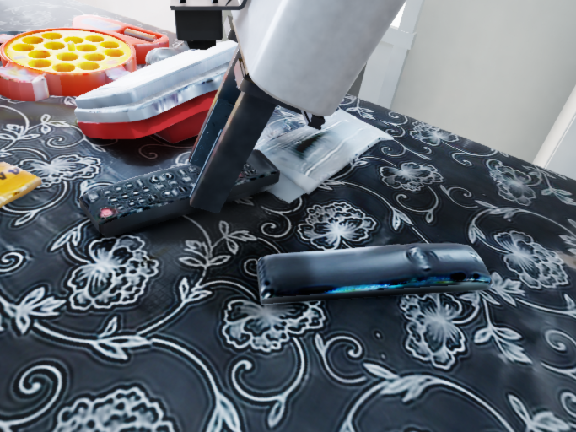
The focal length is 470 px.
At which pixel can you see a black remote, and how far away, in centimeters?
(133,202), 34.8 centimeters

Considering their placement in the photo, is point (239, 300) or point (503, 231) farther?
point (503, 231)

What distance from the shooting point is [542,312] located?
0.355 meters

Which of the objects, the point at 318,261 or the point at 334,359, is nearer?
the point at 334,359

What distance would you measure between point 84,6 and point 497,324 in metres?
0.747

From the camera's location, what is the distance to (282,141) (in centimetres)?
48.9

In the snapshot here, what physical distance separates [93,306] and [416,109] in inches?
75.33

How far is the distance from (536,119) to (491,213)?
5.193 ft

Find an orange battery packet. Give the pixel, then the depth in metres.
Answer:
(2,181), 0.369 metres

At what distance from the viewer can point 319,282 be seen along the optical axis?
32.5cm

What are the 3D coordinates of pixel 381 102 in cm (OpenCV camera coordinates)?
(40.8, -49.4, 203.6)

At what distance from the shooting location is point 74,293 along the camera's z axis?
0.306 meters

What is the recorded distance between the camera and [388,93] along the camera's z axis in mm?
1999

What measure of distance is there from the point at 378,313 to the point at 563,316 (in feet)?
0.475

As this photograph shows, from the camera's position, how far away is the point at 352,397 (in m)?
0.278

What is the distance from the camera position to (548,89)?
5.654ft

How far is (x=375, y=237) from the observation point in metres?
0.397

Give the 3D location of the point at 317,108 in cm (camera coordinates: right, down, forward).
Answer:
(1.3, -4.7, 20.2)

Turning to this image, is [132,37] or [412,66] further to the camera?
[412,66]
